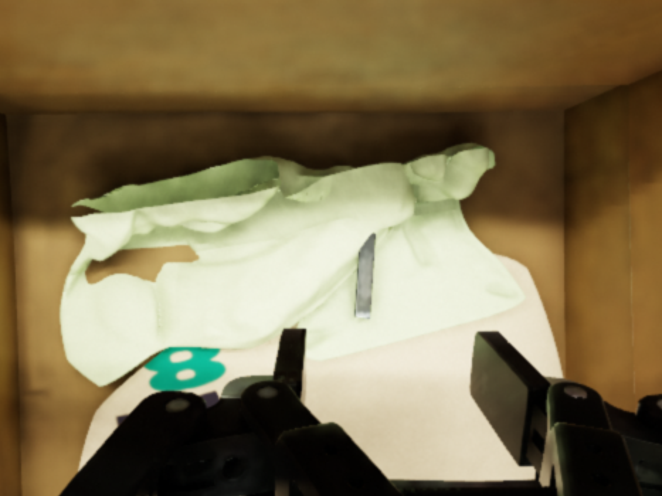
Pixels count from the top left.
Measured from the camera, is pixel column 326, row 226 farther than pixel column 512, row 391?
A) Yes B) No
A)
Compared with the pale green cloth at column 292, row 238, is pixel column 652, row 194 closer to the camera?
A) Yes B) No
A)
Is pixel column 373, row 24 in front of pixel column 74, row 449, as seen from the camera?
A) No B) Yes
B)
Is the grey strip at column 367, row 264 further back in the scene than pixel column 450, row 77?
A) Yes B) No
A)
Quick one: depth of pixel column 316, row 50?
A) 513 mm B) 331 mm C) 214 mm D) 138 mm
C)
